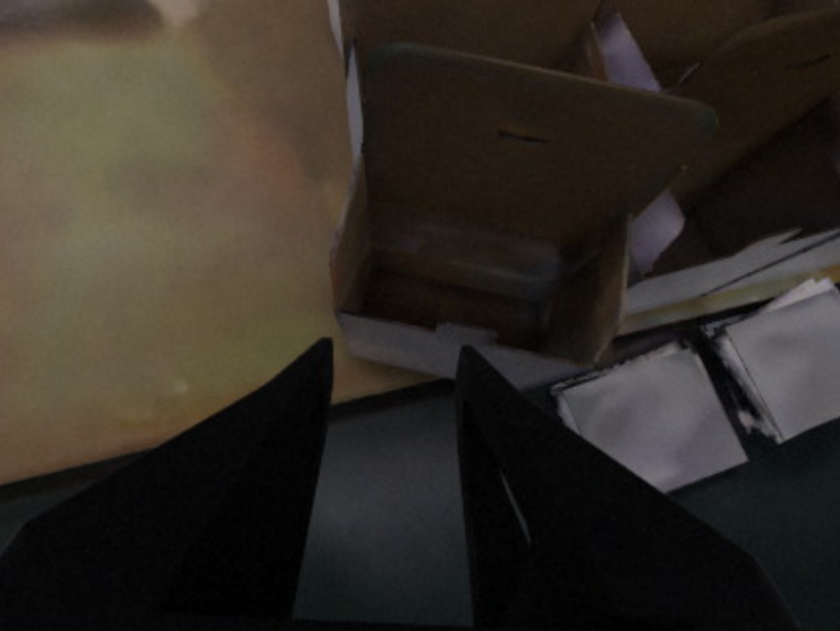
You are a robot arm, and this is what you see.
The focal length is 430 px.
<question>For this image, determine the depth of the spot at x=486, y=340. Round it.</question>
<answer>Around 16 centimetres.</answer>
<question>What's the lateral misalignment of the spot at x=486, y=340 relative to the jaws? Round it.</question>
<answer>Right 3 centimetres.</answer>
